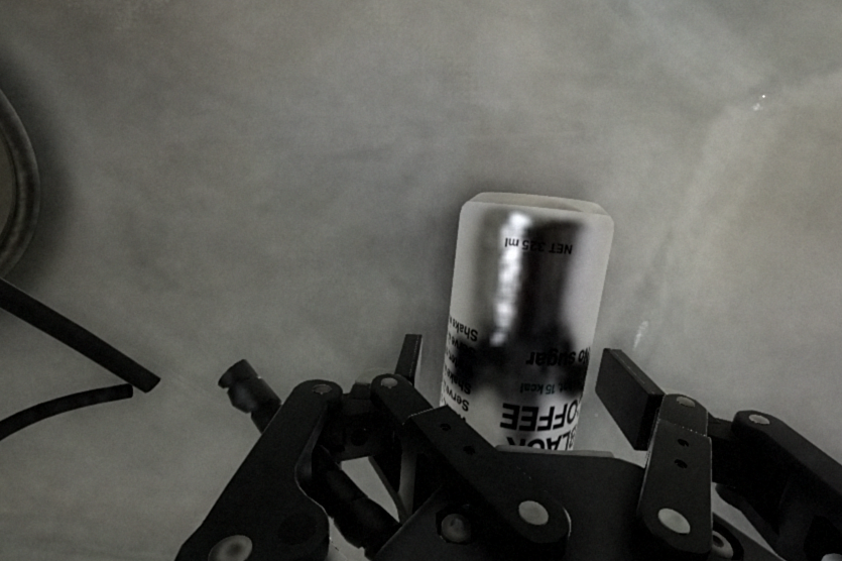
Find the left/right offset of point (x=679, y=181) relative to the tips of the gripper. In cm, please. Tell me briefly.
Roughly 9.4 cm right for point (x=679, y=181).
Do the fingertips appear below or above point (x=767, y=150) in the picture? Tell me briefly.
In the picture, the fingertips are below point (x=767, y=150).
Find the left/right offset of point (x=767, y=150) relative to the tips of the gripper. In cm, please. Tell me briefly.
Roughly 12.9 cm right for point (x=767, y=150).
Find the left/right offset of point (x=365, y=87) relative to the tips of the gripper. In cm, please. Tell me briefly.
Roughly 5.7 cm left for point (x=365, y=87).
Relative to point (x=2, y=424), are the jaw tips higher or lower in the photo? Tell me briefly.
The jaw tips are higher in the photo.
